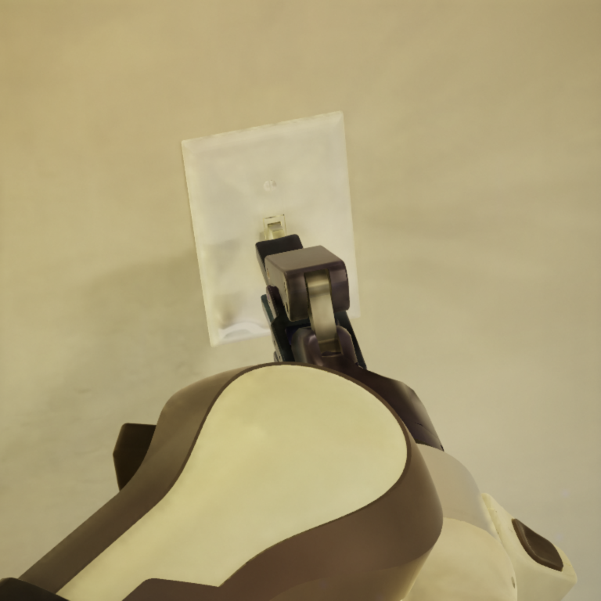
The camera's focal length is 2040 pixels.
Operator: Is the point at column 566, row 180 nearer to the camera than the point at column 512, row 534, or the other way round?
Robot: point at column 512, row 534
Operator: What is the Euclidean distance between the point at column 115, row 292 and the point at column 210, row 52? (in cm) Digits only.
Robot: 14.1
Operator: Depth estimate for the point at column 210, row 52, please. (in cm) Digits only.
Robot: 96.3
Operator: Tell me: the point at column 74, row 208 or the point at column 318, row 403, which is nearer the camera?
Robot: point at column 318, row 403
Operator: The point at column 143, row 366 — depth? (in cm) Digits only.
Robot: 106.2
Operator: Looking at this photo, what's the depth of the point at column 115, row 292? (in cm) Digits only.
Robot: 103.1
